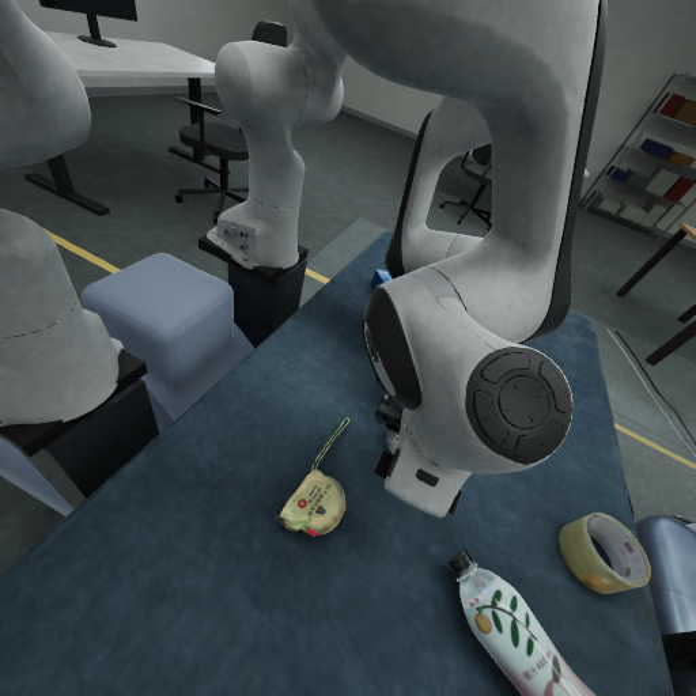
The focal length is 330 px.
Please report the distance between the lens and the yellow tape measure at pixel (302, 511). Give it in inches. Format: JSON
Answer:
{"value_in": 15.8}
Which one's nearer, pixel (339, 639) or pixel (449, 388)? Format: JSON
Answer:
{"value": "pixel (449, 388)"}
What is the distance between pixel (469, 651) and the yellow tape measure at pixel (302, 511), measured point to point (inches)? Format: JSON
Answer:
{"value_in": 9.7}
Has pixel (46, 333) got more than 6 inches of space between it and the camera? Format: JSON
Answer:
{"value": true}
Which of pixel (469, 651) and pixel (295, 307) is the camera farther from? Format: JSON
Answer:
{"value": "pixel (295, 307)"}
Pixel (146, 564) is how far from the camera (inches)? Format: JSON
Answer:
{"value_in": 14.2}
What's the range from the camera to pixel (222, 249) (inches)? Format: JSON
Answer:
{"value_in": 30.3}
